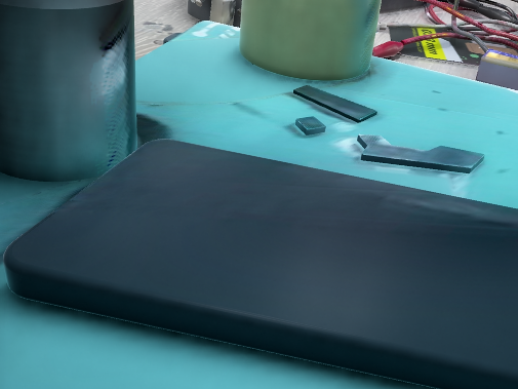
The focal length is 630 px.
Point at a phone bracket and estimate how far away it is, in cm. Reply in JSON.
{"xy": [379, 151], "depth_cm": 23.2}
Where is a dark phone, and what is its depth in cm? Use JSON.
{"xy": [362, 238], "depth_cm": 16.8}
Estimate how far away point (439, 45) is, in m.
0.436
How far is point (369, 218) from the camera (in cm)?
17.7
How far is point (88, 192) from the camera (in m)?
0.169
